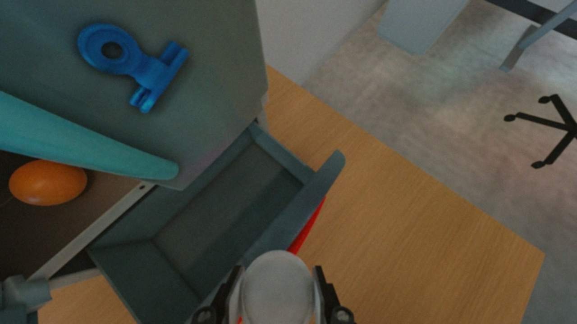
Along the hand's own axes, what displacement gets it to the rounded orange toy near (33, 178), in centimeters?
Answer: The gripper should go 23.6 centimeters to the left, 8.4 centimeters up and 2.1 centimeters forward.
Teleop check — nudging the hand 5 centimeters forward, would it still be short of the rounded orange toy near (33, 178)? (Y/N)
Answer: N
